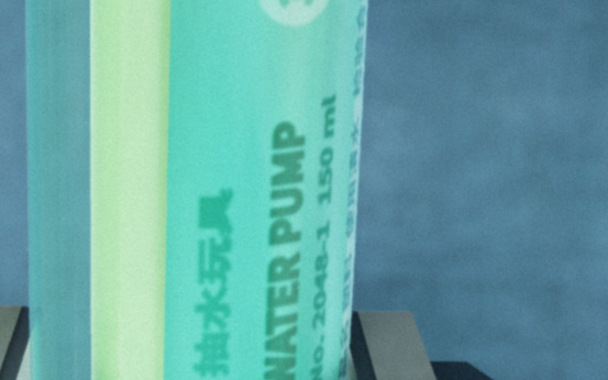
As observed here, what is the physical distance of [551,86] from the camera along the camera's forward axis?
0.221 metres

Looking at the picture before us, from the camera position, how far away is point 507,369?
231 millimetres

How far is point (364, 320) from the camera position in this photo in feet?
0.499

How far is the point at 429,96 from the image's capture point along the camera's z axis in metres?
0.221

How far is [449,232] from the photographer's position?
0.741 feet

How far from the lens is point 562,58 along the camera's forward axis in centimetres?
22.0

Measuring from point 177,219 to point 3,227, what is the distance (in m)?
0.098

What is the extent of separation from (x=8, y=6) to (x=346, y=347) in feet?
0.295

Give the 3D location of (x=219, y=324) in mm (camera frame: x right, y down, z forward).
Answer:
(-7, 11, 132)

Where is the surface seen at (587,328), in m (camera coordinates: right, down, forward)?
(0.039, 0.019, 0.230)

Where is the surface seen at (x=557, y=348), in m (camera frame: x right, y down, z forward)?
(0.035, 0.022, 0.231)

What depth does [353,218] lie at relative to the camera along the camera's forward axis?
141 millimetres

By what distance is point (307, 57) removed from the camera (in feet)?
0.425

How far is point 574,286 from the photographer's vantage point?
0.229m
